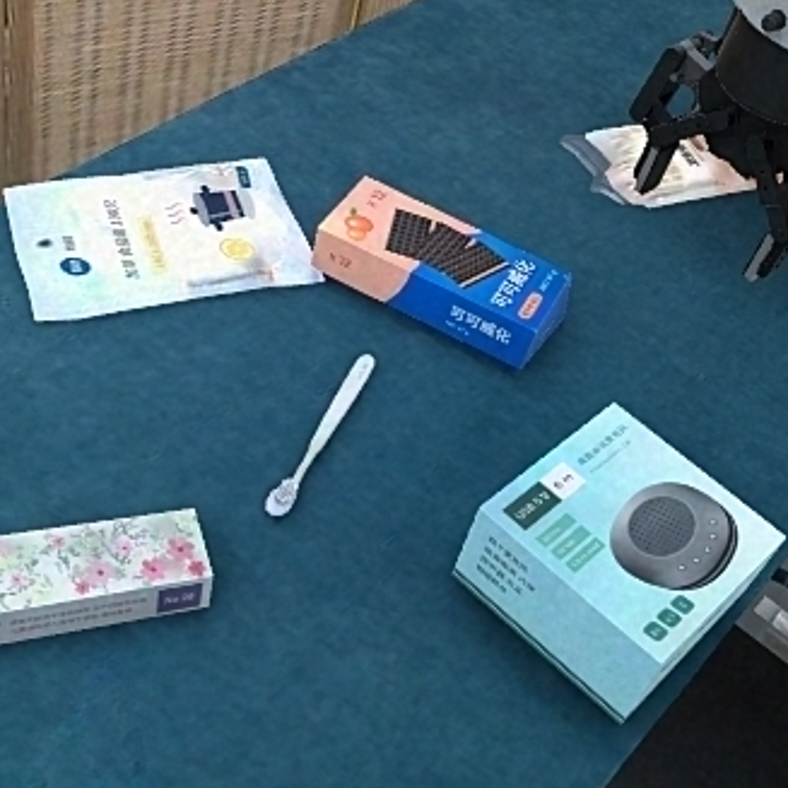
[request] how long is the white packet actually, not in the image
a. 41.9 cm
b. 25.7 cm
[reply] b
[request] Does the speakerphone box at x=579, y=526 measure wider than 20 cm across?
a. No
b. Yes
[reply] a
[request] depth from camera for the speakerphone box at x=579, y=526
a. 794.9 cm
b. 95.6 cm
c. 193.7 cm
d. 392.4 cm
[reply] b
